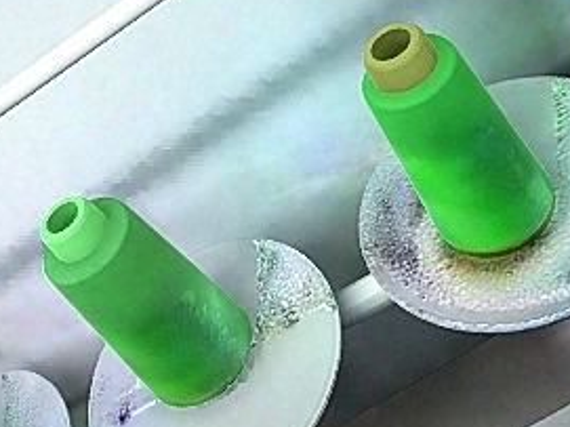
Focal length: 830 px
<question>which of the green thread cone at pixel (419,83) and the spot at (476,228) does the camera see from farther away</question>
<answer>Given the green thread cone at pixel (419,83) and the spot at (476,228), the farther one from the lens is the spot at (476,228).</answer>
<question>How far back from the lens is the spot at (444,194)?</question>
<answer>The spot at (444,194) appears at a camera distance of 0.344 m.</answer>
<question>Now find how far the spot at (444,194) is from the green thread cone at pixel (419,83).</question>
<answer>A straight line from the green thread cone at pixel (419,83) to the spot at (444,194) would be 0.055 m long.</answer>
<question>Estimate depth: the spot at (154,379).</question>
<answer>The range from the camera to the spot at (154,379) is 0.379 m.</answer>
